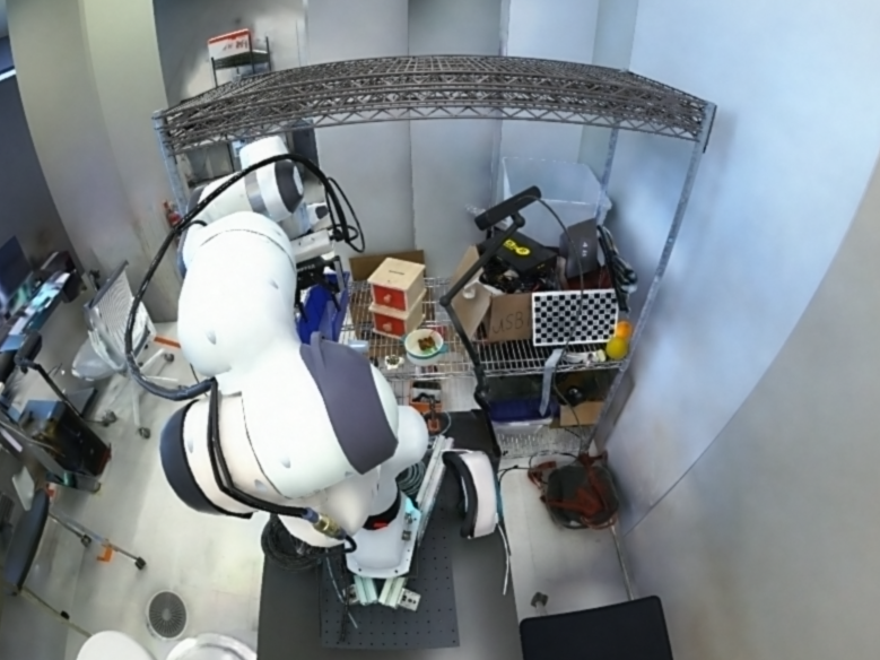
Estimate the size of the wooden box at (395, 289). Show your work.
Real size ≈ 18.5 cm
Edges: (391, 310), (402, 259)
Size in pixels = √((402 - 391)² + (310 - 259)²) = 52 px
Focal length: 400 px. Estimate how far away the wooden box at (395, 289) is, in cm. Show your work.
Depth = focal length × real size / size in pixels = 400 × 18.5 / 52 = 142.3 cm
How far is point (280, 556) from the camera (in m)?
0.798
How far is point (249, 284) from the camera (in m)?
0.269
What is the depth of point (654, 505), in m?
1.333
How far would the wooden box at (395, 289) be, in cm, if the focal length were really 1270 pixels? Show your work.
Depth = focal length × real size / size in pixels = 1270 × 18.5 / 52 = 451.8 cm
